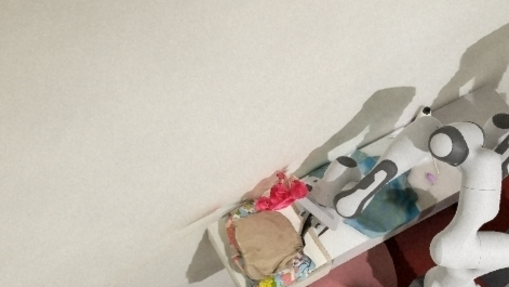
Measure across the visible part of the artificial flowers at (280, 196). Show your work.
Physical span: about 14.3 cm
Edge pixels: (270, 211), (296, 177)
Span in the image = sqrt((296 - 270)^2 + (211 - 177)^2) = 43 px
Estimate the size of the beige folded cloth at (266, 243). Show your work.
Physical span: about 20.7 cm
Edge pixels: (241, 253), (297, 232)
Span in the image = sqrt((297 - 241)^2 + (253 - 232)^2) = 60 px
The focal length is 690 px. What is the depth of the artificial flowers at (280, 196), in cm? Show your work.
Depth = focal length * physical span / span in the image = 690 * 14.3 / 43 = 229.5 cm
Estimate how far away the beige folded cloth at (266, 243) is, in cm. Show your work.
Depth = focal length * physical span / span in the image = 690 * 20.7 / 60 = 238.1 cm
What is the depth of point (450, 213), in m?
2.969
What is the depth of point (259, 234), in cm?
236.7
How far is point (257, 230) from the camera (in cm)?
237.9
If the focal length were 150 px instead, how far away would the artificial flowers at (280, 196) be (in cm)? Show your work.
Depth = focal length * physical span / span in the image = 150 * 14.3 / 43 = 49.9 cm
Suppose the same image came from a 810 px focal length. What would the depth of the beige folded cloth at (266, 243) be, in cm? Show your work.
Depth = focal length * physical span / span in the image = 810 * 20.7 / 60 = 279.4 cm
